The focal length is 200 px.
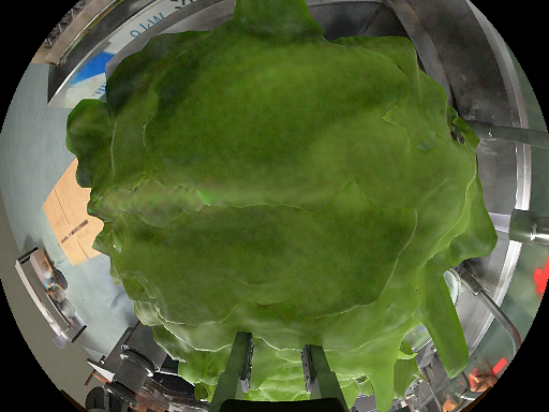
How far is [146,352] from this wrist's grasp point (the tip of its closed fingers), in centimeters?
67.9

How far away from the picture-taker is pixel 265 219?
0.06 m

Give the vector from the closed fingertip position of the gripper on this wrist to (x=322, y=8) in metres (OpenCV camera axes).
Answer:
(0.070, -0.365, 0.082)

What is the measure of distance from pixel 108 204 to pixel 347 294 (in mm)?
102

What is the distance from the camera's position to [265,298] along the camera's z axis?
75 mm

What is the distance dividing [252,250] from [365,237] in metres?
0.04

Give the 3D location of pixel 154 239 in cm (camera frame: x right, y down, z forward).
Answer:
(-4.7, 1.3, 6.7)

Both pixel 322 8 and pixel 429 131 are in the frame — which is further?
pixel 322 8

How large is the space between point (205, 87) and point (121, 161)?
1.67 inches

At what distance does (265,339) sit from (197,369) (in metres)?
0.05

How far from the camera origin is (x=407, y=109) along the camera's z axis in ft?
0.17

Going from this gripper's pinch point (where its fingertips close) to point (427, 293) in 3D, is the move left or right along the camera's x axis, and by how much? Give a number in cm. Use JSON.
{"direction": "right", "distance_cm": 8.5}

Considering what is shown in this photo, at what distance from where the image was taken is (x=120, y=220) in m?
0.07

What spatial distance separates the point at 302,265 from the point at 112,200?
0.258 feet

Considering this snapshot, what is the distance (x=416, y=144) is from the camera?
0.06 meters

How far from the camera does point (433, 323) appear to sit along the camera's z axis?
2.72 inches

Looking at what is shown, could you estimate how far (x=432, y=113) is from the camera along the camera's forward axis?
0.183 ft

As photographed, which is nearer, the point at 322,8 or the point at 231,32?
the point at 231,32

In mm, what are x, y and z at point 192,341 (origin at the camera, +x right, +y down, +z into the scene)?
(-42, 69, 76)

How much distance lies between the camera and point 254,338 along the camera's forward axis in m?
0.09

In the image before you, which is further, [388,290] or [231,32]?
[388,290]

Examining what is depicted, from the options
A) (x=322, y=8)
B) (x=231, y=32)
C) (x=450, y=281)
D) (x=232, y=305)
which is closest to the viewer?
(x=231, y=32)

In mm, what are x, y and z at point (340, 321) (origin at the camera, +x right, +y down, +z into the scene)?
(29, 50, 72)

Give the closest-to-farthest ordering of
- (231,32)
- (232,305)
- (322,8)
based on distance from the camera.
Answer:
1. (231,32)
2. (232,305)
3. (322,8)

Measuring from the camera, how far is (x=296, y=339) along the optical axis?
0.08 metres

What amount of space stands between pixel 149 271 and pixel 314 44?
0.10m

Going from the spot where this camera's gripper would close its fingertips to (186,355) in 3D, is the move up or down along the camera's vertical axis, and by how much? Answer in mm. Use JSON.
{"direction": "down", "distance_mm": 26}
